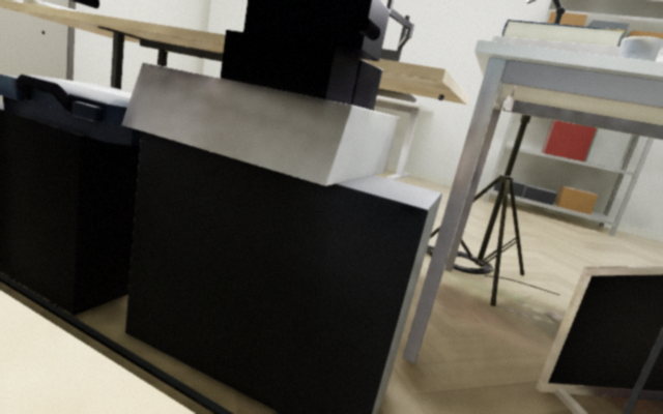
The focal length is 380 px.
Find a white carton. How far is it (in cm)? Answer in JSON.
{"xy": [324, 127], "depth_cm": 55.6}
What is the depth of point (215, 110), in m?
0.628
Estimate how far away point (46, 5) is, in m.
1.564
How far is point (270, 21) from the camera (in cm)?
58.2
